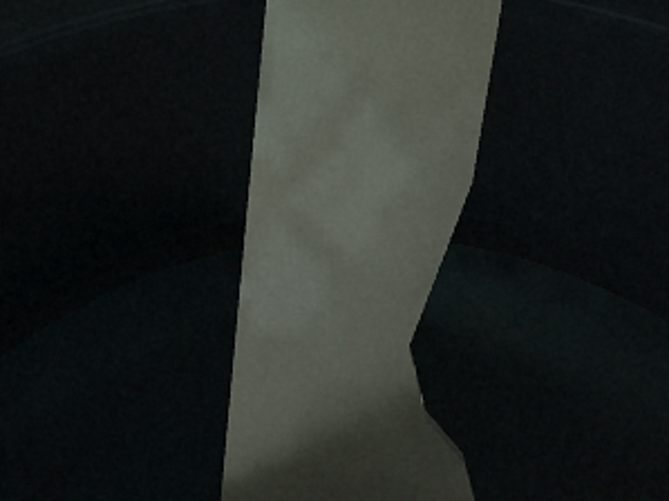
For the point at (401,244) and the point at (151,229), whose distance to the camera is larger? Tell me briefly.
The point at (151,229).
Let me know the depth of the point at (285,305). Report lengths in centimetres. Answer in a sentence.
It's 10.4 cm away.
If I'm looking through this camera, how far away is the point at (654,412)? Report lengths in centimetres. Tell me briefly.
Somewhere near 19.7 cm.
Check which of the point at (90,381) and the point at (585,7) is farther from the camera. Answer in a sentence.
The point at (90,381) is further.
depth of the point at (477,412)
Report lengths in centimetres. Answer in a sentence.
That's 20.2 cm.
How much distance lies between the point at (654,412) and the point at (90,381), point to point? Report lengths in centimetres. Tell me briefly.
~8.2 cm
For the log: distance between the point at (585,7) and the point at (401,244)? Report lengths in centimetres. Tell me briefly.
About 4.7 cm apart.
